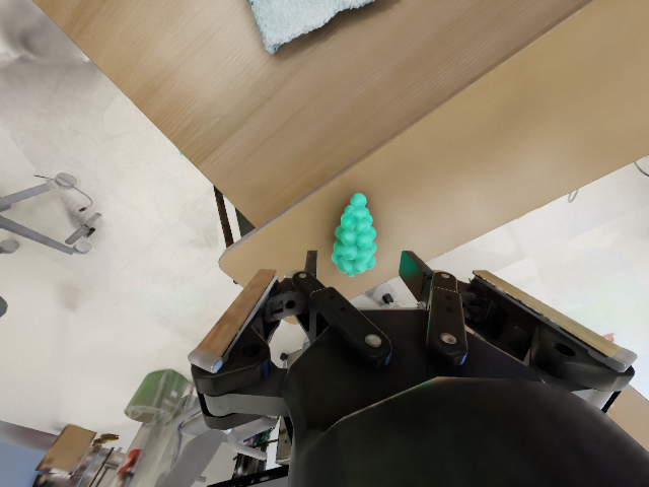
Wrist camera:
Query: Which side would I find pixel <246, 191> on relative to my fingers, left or right?
Result: left
Query: In the photo, does pixel <337, 186> appear to the left of the hand?
Result: yes
Query: My camera shows the green toy grapes seen at <353, 260>; should I move up or down in this frame to point straight at it?
Result: down
